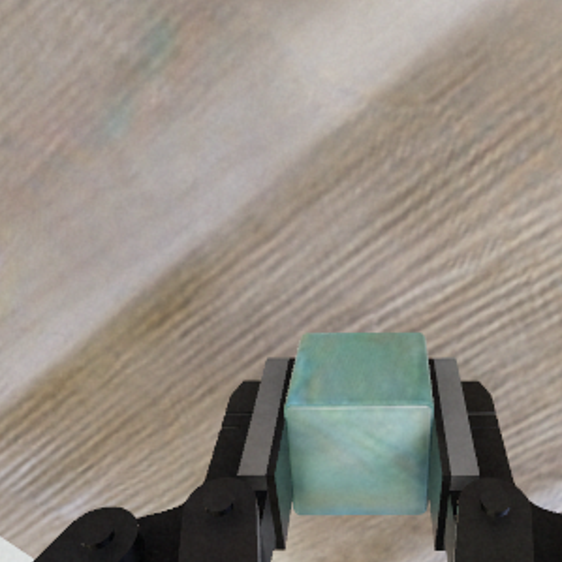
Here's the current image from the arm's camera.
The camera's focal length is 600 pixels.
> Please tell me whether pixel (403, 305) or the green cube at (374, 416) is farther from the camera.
Pixel (403, 305).
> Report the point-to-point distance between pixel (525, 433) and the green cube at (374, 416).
12.3 centimeters.
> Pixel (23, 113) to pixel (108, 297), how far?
5.8 centimeters.
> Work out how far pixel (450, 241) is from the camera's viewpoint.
18.4 centimeters.
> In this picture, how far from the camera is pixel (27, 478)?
25.0 centimeters.
